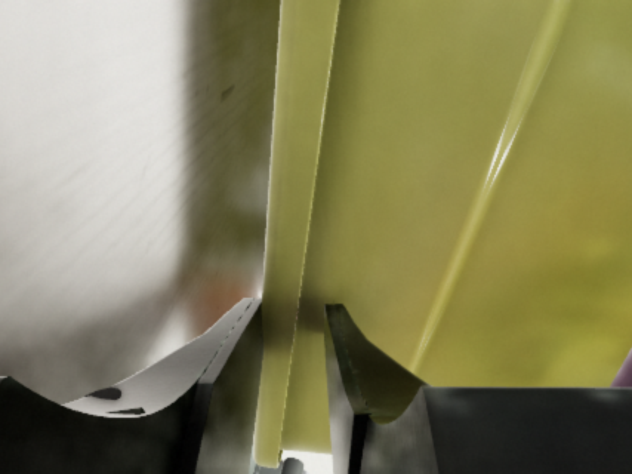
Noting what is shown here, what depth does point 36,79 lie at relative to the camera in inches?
2.33

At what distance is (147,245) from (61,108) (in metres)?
0.05

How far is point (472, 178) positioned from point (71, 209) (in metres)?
0.09

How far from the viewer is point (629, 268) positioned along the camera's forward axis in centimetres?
13.4

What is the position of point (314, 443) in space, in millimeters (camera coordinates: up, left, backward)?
(-85, 1, -198)

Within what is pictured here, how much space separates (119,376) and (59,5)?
0.09 meters

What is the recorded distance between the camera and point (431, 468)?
30mm

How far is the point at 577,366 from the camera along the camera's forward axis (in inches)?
6.34

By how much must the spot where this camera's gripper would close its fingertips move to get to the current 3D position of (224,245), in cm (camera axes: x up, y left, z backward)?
(1.5, 2.8, -4.9)

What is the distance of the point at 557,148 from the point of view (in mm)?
112

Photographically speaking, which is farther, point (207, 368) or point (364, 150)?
point (364, 150)

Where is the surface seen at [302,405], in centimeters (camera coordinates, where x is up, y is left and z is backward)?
(-6.3, 0.5, -18.0)

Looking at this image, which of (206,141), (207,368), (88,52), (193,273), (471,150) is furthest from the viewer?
(193,273)

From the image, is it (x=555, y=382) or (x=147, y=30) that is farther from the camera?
(x=555, y=382)

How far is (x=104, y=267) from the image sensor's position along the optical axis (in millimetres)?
91

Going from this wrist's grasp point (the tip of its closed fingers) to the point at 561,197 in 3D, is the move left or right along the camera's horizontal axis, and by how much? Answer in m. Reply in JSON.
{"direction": "right", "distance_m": 0.069}

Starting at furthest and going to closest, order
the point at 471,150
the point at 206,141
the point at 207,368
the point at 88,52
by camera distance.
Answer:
1. the point at 206,141
2. the point at 471,150
3. the point at 207,368
4. the point at 88,52

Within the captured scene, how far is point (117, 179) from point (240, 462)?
70mm

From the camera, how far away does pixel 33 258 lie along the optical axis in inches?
2.69

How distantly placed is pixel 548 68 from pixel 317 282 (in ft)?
0.25

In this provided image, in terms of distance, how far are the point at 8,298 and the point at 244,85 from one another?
11.1 centimetres

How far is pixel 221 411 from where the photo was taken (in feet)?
0.29

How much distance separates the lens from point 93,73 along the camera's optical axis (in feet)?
0.23

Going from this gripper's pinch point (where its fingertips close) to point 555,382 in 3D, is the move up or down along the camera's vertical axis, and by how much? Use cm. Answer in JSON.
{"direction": "down", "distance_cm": 3.2}

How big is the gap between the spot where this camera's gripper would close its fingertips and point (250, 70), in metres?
0.08

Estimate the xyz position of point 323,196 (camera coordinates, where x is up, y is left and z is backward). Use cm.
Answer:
(1.0, -0.2, -12.0)

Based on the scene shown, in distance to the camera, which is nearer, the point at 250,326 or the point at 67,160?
the point at 67,160
